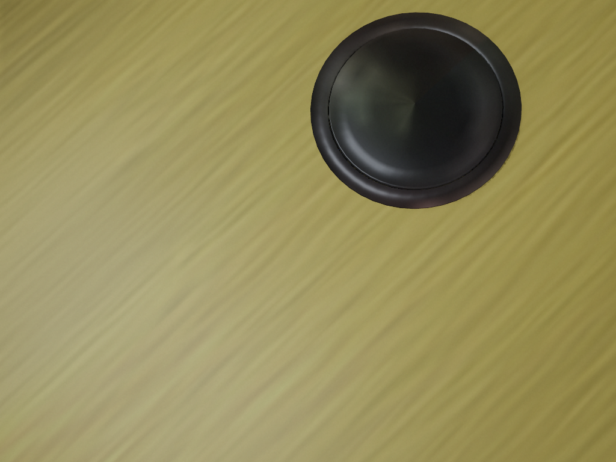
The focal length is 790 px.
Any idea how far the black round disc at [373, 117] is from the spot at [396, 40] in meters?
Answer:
About 0.026m.
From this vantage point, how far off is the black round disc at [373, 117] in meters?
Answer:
I'd estimate 0.226m.
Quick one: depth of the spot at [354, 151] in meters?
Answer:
It's roughly 0.225m from the lens.
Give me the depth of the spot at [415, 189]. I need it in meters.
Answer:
About 0.223m from the camera.
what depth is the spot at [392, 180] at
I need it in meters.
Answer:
Close to 0.222m.
